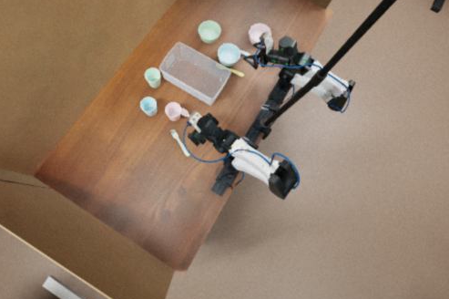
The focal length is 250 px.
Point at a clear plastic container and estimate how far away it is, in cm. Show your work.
Location: (188, 67)
Opposite edges: (165, 56), (222, 88)
Size in the image = √((222 − 165)² + (88 − 56)²) = 65 px
Real size ≈ 32.3 cm
Distance from the camera = focal length × real size ÷ size in the image = 250 × 32.3 ÷ 65 = 124.2 cm
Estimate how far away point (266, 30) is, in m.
1.367
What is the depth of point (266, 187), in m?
1.935
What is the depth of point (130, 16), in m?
1.171
